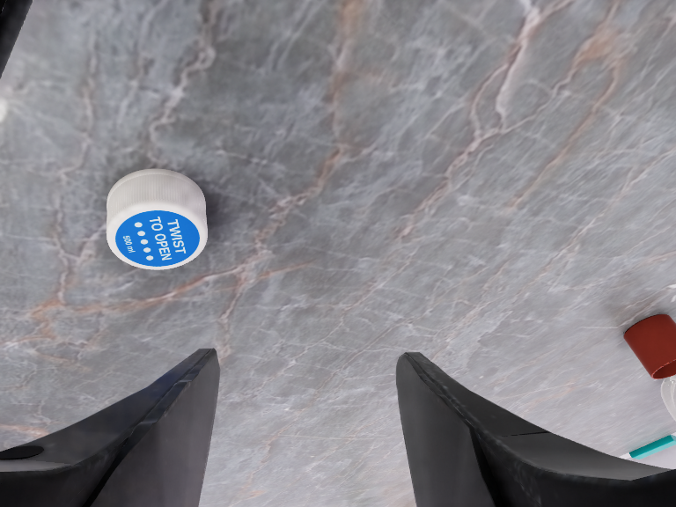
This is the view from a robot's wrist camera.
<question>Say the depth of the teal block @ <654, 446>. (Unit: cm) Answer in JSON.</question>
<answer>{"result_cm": 60.1}</answer>
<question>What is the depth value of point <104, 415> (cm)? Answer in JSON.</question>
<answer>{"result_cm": 8.9}</answer>
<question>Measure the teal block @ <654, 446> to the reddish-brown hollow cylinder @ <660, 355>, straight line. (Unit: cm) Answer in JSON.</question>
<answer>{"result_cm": 37.4}</answer>
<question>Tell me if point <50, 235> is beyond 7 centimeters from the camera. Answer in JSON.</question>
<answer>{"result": true}</answer>
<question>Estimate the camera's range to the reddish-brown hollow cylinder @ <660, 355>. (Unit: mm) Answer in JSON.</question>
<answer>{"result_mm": 311}</answer>
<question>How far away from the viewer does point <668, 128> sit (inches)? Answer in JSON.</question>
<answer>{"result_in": 7.7}</answer>
